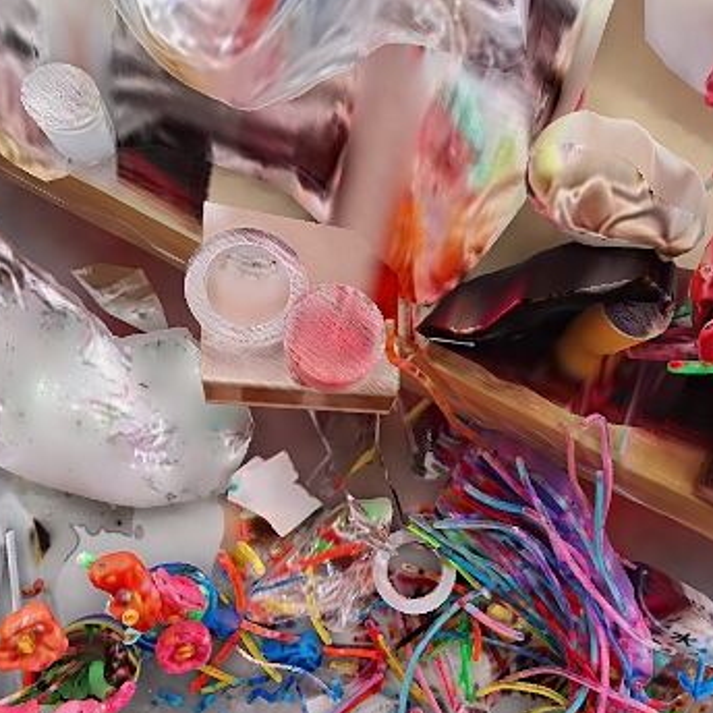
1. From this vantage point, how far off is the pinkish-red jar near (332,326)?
Around 30.3 centimeters
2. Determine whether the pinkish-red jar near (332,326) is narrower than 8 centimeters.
Yep
